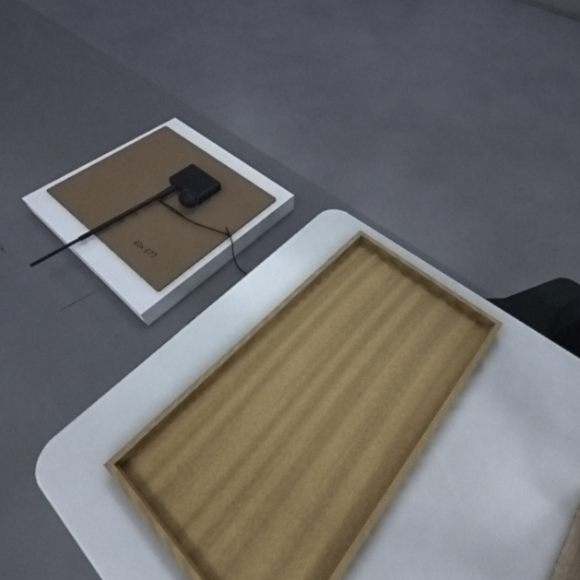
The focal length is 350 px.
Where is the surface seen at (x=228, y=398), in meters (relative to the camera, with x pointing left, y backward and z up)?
(0.080, -0.458, -0.141)

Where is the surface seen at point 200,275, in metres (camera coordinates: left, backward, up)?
(0.367, -1.443, 0.061)

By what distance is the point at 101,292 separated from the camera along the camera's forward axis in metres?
1.444

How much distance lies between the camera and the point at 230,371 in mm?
477

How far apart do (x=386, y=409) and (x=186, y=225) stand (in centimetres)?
127.7

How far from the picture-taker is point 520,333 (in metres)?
0.536

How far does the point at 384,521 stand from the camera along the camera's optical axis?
0.399m

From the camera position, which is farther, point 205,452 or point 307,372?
point 307,372

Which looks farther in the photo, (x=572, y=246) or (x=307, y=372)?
(x=572, y=246)

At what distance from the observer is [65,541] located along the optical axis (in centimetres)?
101.2

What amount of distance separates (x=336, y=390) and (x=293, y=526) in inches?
6.31

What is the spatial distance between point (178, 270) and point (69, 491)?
3.450ft

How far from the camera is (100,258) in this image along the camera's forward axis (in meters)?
1.417

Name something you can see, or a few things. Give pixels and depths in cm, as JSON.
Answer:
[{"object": "white box", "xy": [257, 226], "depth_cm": 156.3}, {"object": "wooden tray wall", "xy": [345, 249], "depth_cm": 57.7}, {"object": "black equipment", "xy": [194, 195], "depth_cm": 151.3}, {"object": "flat brown panel", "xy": [147, 253], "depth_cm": 142.9}]

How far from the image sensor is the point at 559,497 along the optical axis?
419 mm

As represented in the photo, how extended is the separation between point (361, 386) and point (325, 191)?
58.34 inches

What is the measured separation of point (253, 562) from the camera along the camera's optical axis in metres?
0.369

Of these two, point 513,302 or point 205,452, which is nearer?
point 205,452
